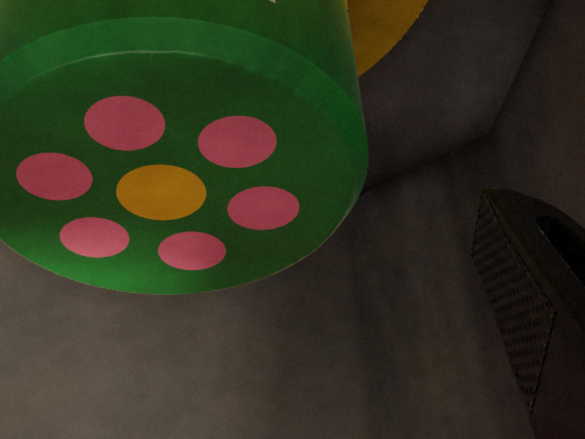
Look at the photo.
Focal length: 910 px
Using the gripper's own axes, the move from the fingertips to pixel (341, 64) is 0.7 inches right, 0.7 inches up and 0.2 inches forward.
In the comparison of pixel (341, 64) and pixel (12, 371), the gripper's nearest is pixel (341, 64).
